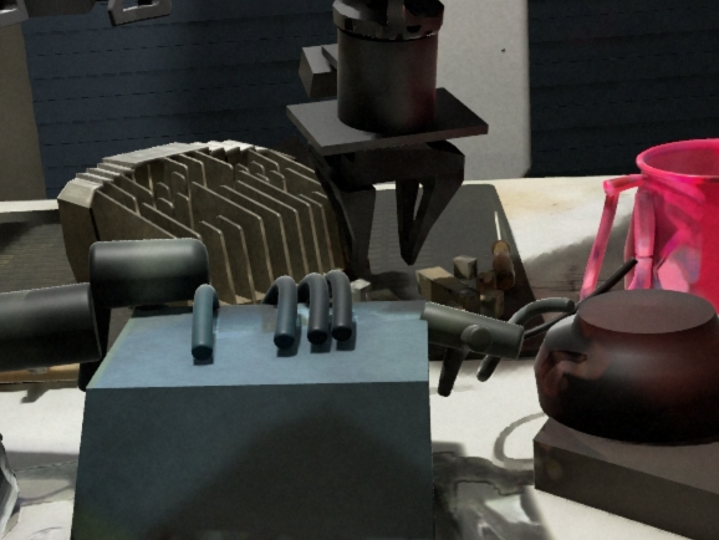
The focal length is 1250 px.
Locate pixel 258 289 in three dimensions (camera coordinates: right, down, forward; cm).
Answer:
(-6.8, 1.3, 83.1)

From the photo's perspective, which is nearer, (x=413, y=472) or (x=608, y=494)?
(x=413, y=472)

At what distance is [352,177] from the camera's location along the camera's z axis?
0.71 metres

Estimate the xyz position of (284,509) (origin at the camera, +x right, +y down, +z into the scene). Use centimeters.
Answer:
(-3.1, 10.0, 52.0)

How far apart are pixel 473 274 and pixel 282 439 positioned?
1.252 feet

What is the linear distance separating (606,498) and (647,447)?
30 millimetres

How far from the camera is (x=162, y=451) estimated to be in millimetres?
519

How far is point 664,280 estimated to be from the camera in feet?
2.36

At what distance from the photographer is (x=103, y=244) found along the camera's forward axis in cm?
60.3

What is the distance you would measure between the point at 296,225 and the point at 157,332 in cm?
26.1

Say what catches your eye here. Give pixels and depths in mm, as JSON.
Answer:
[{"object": "brown handled screwdriver", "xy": [505, 250], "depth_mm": 899}, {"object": "blue-grey box", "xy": [260, 429], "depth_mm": 515}, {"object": "dark maroon rounded container", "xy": [686, 391], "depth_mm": 554}]

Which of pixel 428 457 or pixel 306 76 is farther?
pixel 306 76

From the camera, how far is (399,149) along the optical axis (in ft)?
2.33

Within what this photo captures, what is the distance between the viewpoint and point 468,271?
0.87 meters

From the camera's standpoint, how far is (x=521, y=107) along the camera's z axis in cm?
124.0

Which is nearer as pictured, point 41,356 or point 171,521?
point 171,521

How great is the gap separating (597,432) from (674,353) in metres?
0.05

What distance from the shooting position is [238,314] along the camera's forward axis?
59.9 cm
